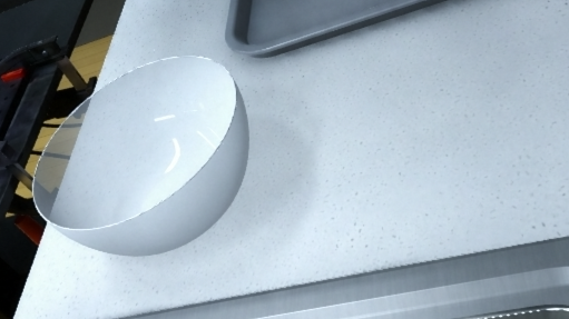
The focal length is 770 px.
Planning a pinch grasp on the translucent bowl seen at 136,159: how wide is it, in centimeters? Use a full sentence.

The estimated width of the translucent bowl seen at 136,159 is 20.0 centimetres.

